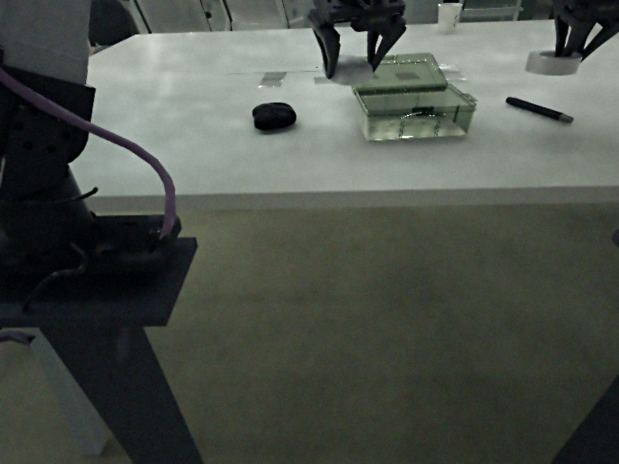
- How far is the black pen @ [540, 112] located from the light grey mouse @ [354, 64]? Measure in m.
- ~0.348m.
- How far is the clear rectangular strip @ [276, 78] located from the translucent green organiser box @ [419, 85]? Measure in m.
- ~0.363m.
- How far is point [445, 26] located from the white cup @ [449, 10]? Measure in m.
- ~0.047m.
